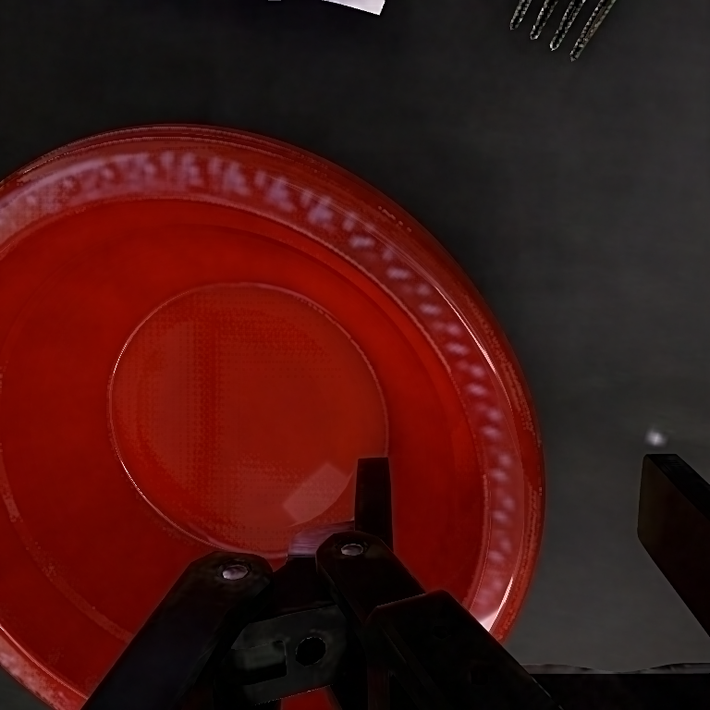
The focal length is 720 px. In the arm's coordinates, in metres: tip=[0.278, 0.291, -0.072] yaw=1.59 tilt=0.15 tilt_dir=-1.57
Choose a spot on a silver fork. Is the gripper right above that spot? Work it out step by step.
Silver fork: pixel (599, 12)
Going straight down, the gripper lands at: (508, 475)
Gap right in the picture ≈ 0.019 m
Gap up in the picture ≈ 0.108 m
Picture right, in the arm's axes = (cos(yaw), sin(yaw)) = (cos(1.59), sin(1.59)) = (-0.019, 1.000)
Picture up, in the arm's axes = (-sin(yaw), cos(yaw)) = (-1.000, -0.019)
Move = gap right × picture right + gap up × picture up = 0.019 × (-0.019, 1.000) + 0.108 × (-1.000, -0.019) = (-0.108, 0.017) m
Goal = tip + move = (0.278, 0.291) + (-0.108, 0.017) = (0.170, 0.308) m
Length of the move = √((-0.108)² + 0.017²) = 0.109 m
Lined up (within 0.02 m)? 0.109 ≥ 0.02, so no
